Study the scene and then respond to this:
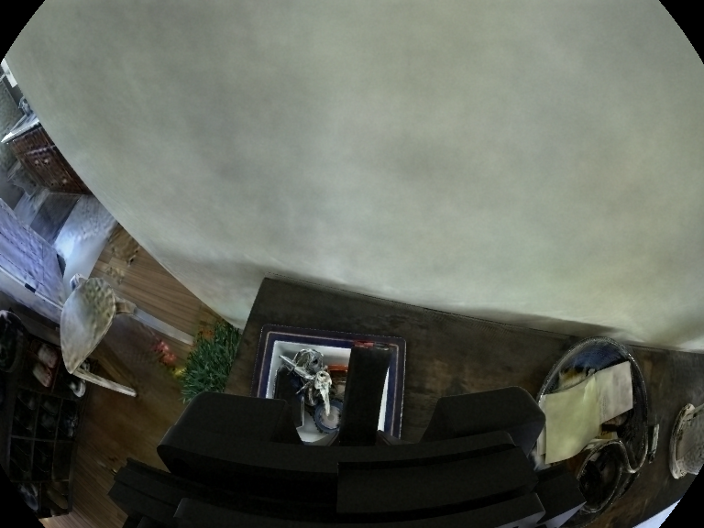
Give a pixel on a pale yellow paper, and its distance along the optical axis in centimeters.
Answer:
[578,422], 23.6 centimeters

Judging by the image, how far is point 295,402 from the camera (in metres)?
0.269

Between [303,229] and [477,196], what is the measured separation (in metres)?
0.154

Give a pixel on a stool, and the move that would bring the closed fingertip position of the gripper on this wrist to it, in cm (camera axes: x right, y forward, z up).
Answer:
(80, 335), offset (-85.6, 42.0, -12.9)

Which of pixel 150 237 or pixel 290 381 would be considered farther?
pixel 150 237

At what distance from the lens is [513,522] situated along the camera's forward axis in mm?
20

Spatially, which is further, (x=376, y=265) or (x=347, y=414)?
(x=376, y=265)

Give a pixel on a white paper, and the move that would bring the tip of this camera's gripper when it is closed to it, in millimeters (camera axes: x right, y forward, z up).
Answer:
(617, 387), offset (392, 113, -86)

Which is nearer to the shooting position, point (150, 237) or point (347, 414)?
point (347, 414)

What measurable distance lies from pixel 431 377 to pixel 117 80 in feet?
1.407

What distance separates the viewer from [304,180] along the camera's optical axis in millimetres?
195

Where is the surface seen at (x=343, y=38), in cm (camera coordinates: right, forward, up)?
(-0.4, 10.0, 10.5)

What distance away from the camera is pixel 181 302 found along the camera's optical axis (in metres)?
1.122

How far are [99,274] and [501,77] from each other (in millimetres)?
1907

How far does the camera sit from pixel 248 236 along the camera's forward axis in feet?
0.960

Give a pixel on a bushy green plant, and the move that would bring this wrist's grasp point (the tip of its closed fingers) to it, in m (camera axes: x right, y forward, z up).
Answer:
[206, 383], offset (-0.406, 0.517, -0.235)

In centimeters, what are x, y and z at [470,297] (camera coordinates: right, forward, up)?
(13.4, 29.4, -3.8)

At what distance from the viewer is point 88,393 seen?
85.2 centimetres

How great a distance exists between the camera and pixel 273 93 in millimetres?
134

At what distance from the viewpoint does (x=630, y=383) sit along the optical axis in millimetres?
239

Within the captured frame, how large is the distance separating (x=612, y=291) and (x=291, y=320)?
38.4 centimetres
